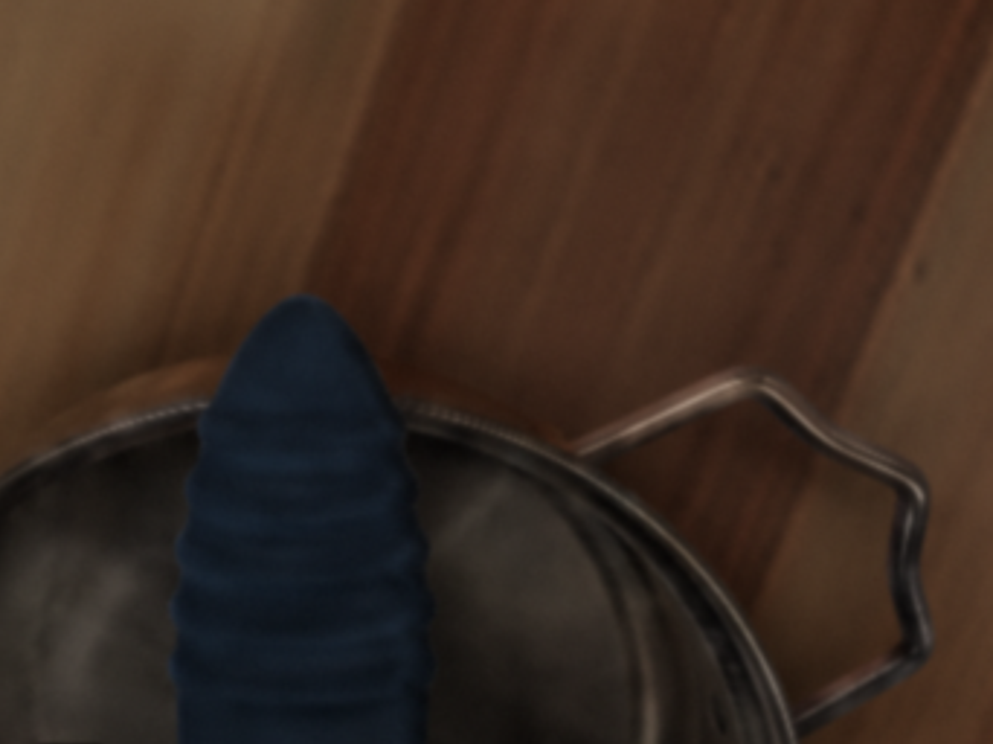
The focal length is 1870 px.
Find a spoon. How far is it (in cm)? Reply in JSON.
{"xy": [259, 556], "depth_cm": 15.7}
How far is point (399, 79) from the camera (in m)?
0.194
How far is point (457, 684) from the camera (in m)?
0.209
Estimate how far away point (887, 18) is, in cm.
19.3
